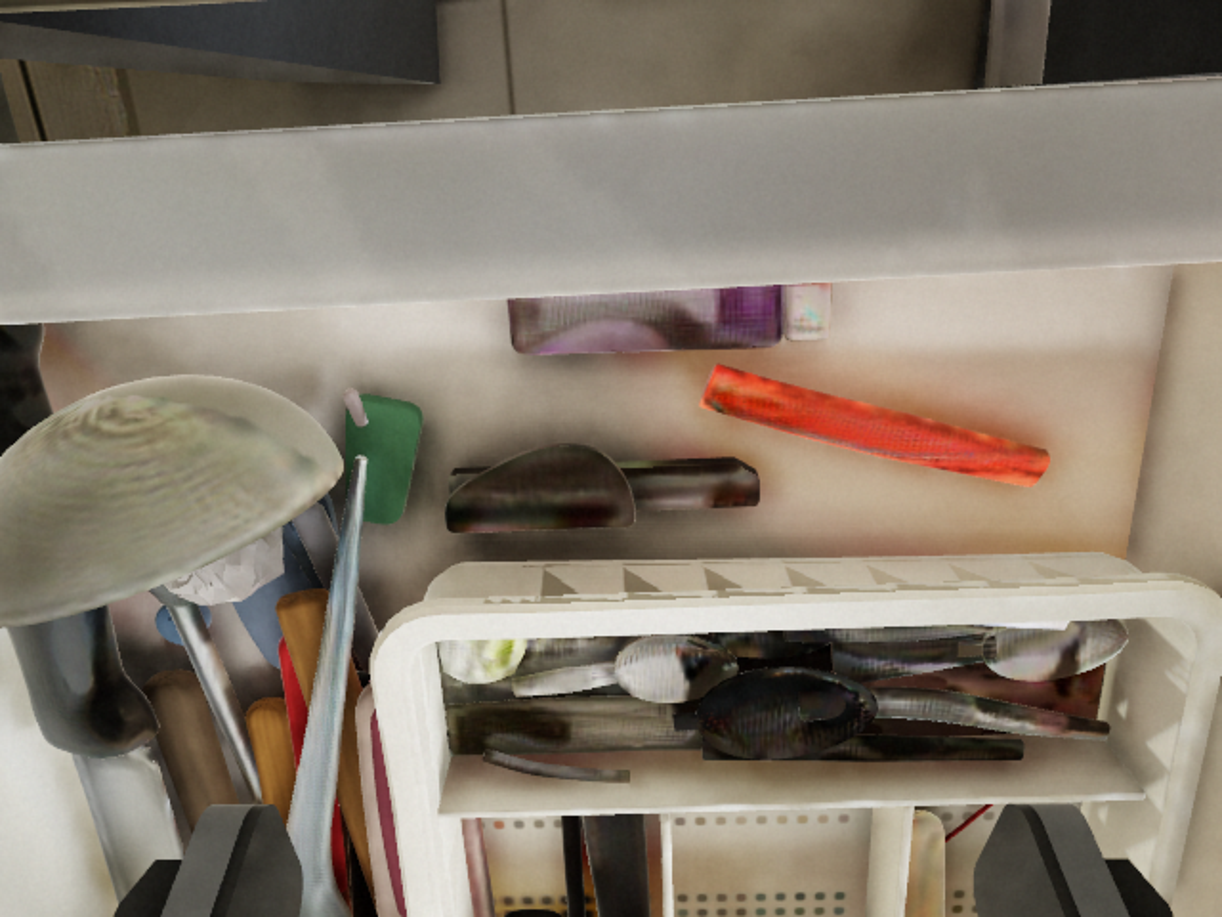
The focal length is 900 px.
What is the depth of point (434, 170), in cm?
9.5
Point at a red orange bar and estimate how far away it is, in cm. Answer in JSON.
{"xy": [816, 411], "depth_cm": 22.5}
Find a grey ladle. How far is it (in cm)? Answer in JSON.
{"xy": [216, 461], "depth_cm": 17.7}
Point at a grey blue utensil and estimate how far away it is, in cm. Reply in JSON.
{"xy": [314, 862], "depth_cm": 26.1}
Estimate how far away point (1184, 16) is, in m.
0.481
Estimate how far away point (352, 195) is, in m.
0.096
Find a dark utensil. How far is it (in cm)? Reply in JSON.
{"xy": [568, 499], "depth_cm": 22.6}
